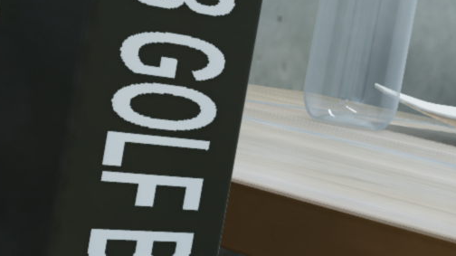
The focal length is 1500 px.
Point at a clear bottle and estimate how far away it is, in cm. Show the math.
Pixel: (377, 29)
Endpoints: (317, 10), (412, 27)
Apparent size = √((412 - 317)² + (27 - 10)²) = 97 px
Physical size ≈ 6.2 cm
Depth = focal length · physical size / apparent size = 1500 · 6.2 / 97 = 95.9 cm
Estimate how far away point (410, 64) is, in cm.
157.0
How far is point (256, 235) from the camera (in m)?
0.501
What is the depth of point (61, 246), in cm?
30.8
